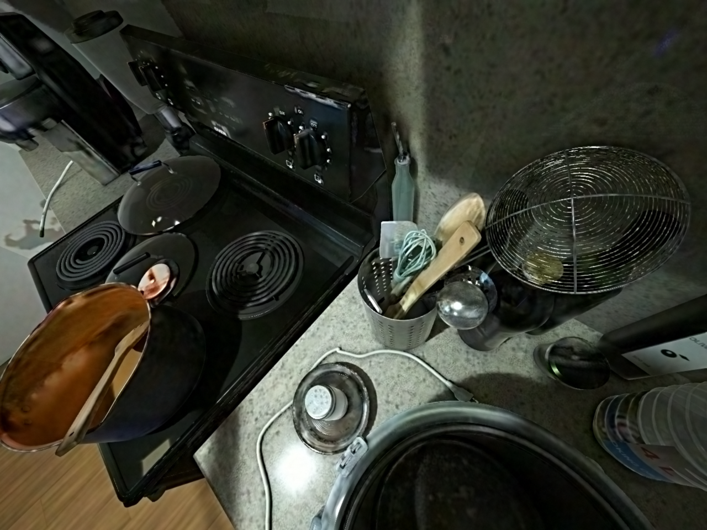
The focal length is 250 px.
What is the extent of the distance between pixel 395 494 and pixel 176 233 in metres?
0.731

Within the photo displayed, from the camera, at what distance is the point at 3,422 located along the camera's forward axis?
33.6cm

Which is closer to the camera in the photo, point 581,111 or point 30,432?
point 581,111

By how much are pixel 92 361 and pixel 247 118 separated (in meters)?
0.536

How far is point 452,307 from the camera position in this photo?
0.287 m

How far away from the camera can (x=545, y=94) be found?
255 mm

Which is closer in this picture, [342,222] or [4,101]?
[342,222]

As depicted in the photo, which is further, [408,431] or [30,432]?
[30,432]

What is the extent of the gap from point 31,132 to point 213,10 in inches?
26.12

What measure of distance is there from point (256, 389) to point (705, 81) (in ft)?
2.132

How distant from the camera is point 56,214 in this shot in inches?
34.34

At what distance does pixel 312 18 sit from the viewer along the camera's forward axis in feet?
1.193

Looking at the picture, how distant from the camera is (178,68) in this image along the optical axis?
21.04 inches

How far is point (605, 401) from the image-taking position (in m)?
0.371

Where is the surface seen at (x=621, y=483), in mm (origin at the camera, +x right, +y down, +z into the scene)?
(363, 296, 343)

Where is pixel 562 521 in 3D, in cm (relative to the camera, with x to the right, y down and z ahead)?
(21.1, 26.0, 25.6)

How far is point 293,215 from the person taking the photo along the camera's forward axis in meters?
0.637
